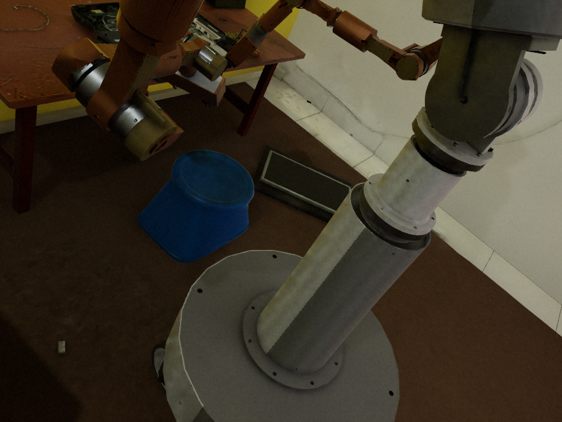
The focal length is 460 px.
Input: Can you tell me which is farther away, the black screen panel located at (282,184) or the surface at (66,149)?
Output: The black screen panel located at (282,184)
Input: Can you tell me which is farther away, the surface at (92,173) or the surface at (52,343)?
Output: The surface at (92,173)
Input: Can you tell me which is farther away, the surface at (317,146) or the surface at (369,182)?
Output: The surface at (317,146)
